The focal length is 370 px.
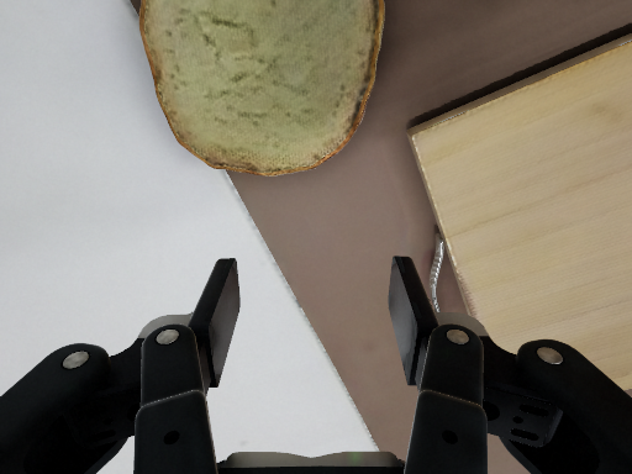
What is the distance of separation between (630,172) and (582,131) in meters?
0.038

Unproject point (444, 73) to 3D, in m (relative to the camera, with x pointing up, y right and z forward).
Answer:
(0.085, 0.067, 0.194)

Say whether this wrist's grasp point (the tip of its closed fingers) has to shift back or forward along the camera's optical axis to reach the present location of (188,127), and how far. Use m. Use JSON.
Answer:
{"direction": "forward", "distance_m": 0.054}

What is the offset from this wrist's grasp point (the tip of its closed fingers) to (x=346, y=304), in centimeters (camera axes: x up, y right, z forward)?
(-3.4, 2.2, 12.6)

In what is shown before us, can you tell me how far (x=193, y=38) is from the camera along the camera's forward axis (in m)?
0.172

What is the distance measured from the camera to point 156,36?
171mm

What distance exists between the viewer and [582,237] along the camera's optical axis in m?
0.217

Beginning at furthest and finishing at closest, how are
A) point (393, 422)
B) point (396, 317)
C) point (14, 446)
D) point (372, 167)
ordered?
point (393, 422) > point (372, 167) > point (396, 317) > point (14, 446)

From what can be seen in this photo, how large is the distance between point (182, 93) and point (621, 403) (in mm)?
195

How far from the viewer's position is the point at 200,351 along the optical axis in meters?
0.093

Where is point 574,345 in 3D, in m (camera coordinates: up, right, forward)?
(-0.073, 0.176, 0.253)

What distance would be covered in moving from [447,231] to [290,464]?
0.178m

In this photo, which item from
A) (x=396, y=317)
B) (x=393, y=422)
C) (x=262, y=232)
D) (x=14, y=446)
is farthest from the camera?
(x=393, y=422)

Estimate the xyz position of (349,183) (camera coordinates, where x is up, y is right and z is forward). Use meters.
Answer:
(0.032, 0.020, 0.221)

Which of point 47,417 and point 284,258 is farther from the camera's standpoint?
point 284,258

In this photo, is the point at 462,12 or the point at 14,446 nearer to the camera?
the point at 14,446

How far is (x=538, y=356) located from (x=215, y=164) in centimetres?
16.8

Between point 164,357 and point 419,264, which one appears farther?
point 419,264

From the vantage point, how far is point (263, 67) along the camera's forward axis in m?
0.176

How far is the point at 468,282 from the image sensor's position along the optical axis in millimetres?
232

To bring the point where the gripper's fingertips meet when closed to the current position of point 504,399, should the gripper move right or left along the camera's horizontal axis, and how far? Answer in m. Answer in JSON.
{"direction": "right", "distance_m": 0.042}

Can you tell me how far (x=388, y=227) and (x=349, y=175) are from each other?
42 millimetres

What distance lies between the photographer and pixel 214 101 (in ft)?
0.603

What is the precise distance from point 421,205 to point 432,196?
0.019 metres

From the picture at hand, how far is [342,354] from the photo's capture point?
0.931ft

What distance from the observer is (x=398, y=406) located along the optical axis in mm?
307

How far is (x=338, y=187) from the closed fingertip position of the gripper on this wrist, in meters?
0.098
